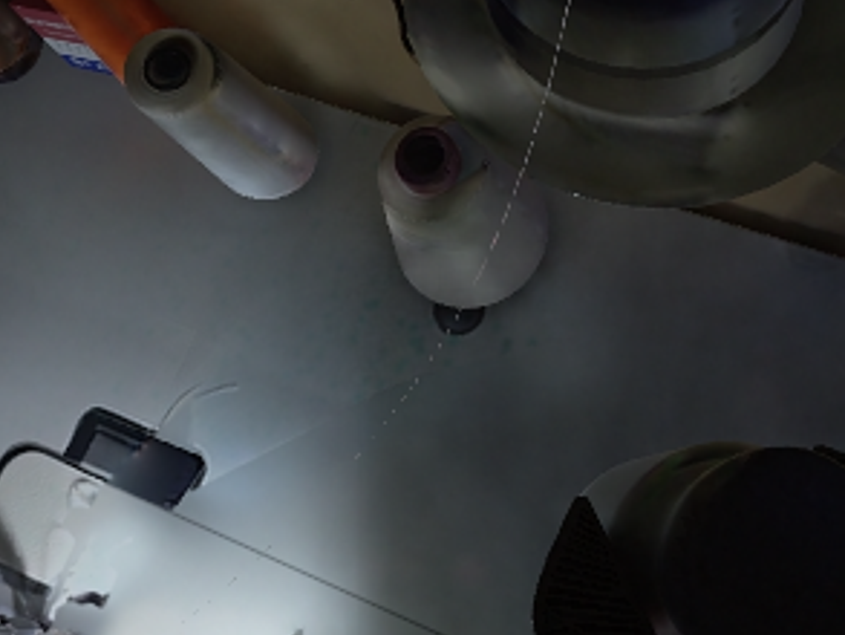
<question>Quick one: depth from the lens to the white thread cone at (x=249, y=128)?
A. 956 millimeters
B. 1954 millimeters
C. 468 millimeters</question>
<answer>C</answer>
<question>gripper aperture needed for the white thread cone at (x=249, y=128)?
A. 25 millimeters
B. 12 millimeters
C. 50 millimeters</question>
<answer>C</answer>
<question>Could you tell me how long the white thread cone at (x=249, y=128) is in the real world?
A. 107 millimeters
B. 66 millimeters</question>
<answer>A</answer>
